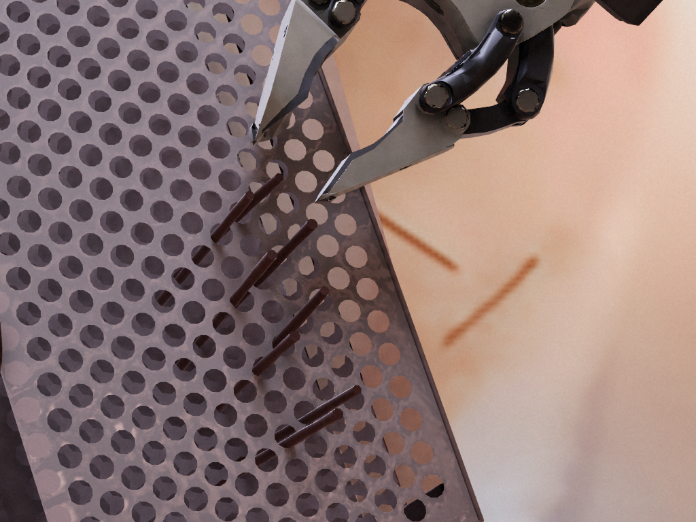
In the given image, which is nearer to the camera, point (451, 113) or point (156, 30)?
point (451, 113)

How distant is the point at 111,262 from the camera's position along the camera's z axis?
737 mm

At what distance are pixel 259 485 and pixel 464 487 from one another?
2.85 inches

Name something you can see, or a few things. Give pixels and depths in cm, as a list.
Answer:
- thin dark brown rod (234,300): 74.6 cm

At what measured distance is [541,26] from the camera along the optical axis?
0.729 meters

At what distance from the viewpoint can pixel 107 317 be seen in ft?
2.541

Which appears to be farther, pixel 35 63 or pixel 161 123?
pixel 161 123

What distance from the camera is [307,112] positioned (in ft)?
2.572

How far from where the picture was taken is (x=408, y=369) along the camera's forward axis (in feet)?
2.507

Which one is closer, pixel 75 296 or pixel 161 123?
pixel 75 296

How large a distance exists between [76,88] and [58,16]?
8.1 cm

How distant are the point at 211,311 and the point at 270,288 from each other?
0.076ft

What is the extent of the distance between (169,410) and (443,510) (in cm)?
9.8

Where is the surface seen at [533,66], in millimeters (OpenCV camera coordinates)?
(60, -63, 734)

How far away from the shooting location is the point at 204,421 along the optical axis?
2.396 feet

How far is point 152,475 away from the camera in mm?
717

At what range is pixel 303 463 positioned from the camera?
78.3 cm

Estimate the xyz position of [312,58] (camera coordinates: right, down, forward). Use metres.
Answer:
(-0.011, -0.063, 0.706)
